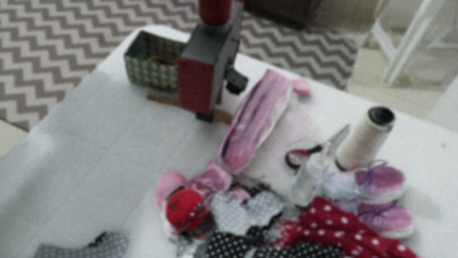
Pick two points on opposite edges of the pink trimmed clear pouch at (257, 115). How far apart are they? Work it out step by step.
True span ≈ 16.3 cm
Edge pixels: (219, 161), (288, 80)
Apparent span = √((288 - 219)² + (161 - 80)²) = 106 px
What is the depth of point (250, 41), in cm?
193.1
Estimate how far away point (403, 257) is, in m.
0.457
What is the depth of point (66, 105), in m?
0.602
